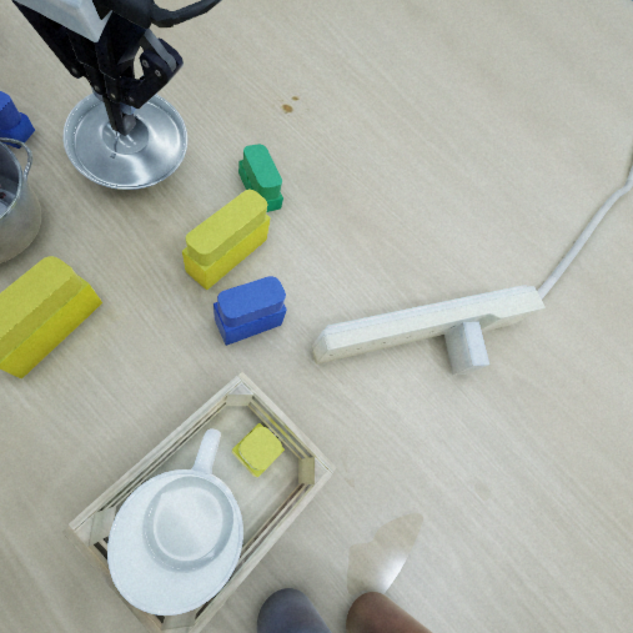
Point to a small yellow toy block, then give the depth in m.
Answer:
[250,453], 0.261 m

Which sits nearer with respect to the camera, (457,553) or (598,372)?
(457,553)

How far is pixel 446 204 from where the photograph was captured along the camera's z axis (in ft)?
1.667

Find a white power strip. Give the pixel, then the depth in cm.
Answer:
(508, 304), 39.7 cm

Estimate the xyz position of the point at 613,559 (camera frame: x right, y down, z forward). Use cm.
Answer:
(30.6, 25.2, 35.9)

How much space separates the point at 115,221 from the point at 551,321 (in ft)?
1.742

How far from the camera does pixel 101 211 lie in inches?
15.04

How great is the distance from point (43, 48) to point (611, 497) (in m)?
0.841

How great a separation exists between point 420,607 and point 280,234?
398 millimetres

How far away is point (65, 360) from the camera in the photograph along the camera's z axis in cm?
31.4

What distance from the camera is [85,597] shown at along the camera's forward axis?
24.8 cm

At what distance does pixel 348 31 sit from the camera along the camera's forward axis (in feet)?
2.002

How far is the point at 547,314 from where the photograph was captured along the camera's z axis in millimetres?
472

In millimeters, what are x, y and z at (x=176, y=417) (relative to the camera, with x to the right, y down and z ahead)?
(-129, 94, 316)

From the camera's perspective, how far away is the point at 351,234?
17.69 inches

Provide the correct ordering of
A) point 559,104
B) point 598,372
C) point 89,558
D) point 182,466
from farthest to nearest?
point 559,104, point 598,372, point 182,466, point 89,558

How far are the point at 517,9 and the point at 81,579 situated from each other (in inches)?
43.64

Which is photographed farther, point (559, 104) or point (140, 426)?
point (559, 104)

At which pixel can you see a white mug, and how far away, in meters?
(174, 517), 0.266 meters

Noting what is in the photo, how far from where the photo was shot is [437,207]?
50.2 cm
